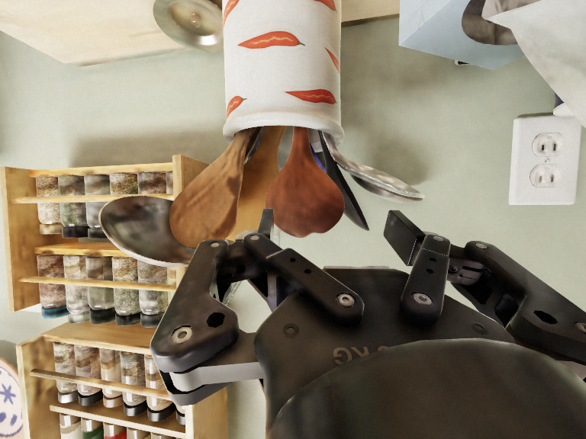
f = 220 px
[request] depth of the dark wooden spoon at <292, 194>
Measure in inches. Roughly is fine. Write numbers in words.
[reply] seven inches
[request] At what distance from the camera does the wide wooden spoon at <212, 188> appear, in inches? Roughly is fine. Write numbers in words.
[reply] nine inches
[request] The surface at <496, 125> or the surface at <397, 250>, which one's closer?
[reply] the surface at <397, 250>
